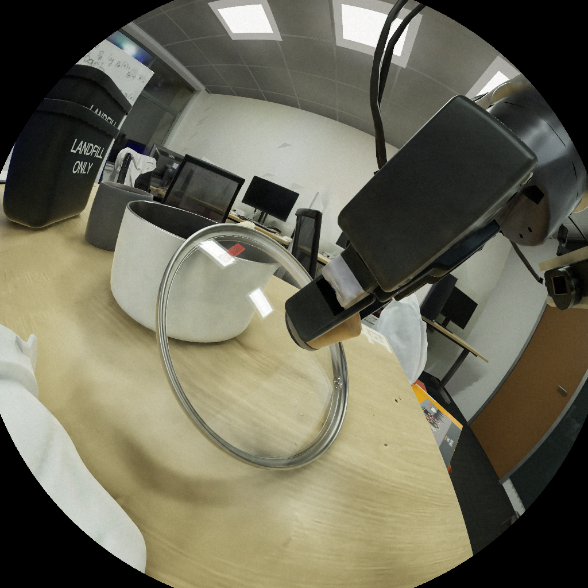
Seen from the camera, the black landfill bin located at (83, 167) lies at a depth of 0.175 m.
Seen from the camera, point (372, 431) lies at a depth of 0.158 m.
Seen from the camera, the clear glass lid located at (223, 393) lies at a depth of 0.079 m.
Seen from the camera, point (141, 451) lies at a depth of 0.067 m.
Seen from the camera, point (162, 246) lies at a depth of 0.121 m.
Seen from the camera, point (317, 239) lies at a depth of 1.065 m.
The straight-line distance between point (317, 239) and the black landfill bin located at (83, 167) is 0.992 m.
The estimated depth of point (436, 232) from the camera is 0.042 m.
